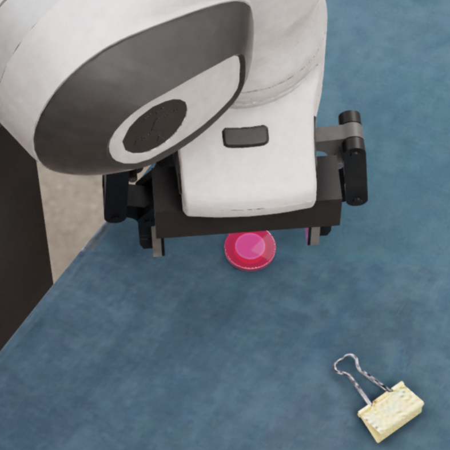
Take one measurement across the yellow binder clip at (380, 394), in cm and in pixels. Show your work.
Real size: about 5.3 cm
Opposite edges: (350, 353), (402, 425)
Size in pixels = sqrt((402 - 350)^2 + (425 - 353)^2) = 89 px
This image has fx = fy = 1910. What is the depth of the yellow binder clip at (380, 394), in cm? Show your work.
Distance from the camera = focal length * real size / size in pixels = 1910 * 5.3 / 89 = 113.7 cm
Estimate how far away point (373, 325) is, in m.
1.110
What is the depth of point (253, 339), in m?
1.103
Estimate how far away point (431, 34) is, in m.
1.224
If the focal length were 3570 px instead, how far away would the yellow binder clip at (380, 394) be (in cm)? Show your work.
Distance from the camera = focal length * real size / size in pixels = 3570 * 5.3 / 89 = 212.6 cm
